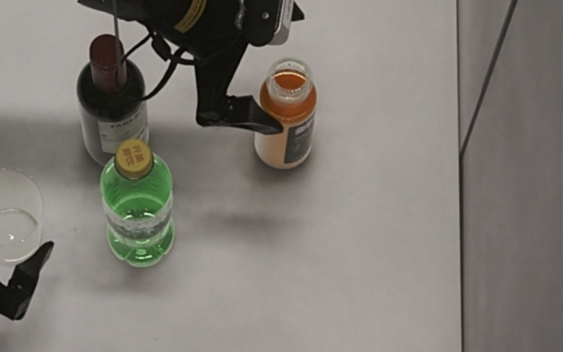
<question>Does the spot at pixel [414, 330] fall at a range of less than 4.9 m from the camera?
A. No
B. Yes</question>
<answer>B</answer>
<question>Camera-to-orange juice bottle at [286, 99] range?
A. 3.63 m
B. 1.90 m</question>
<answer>B</answer>
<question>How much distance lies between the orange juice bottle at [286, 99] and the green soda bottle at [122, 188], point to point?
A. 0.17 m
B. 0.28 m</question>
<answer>A</answer>
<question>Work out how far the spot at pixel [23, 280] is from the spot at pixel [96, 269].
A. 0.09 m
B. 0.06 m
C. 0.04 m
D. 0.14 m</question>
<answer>D</answer>
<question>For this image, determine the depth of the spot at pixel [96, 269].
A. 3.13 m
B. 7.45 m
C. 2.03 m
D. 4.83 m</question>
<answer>C</answer>
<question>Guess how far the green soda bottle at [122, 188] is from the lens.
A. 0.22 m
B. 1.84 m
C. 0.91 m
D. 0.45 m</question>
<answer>B</answer>
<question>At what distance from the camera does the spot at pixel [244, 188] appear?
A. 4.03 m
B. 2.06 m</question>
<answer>B</answer>
